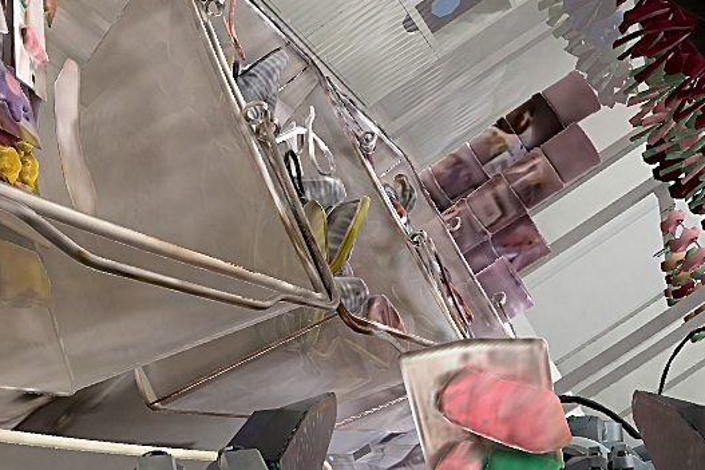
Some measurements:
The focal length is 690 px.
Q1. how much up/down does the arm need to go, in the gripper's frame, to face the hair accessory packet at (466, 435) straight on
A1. 4.2 cm down

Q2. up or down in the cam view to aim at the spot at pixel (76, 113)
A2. up

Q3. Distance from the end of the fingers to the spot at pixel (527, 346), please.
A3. 7.1 cm

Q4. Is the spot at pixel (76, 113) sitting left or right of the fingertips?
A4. left

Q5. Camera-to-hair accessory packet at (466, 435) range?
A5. 26.2 cm

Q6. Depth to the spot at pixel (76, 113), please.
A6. 38.8 cm

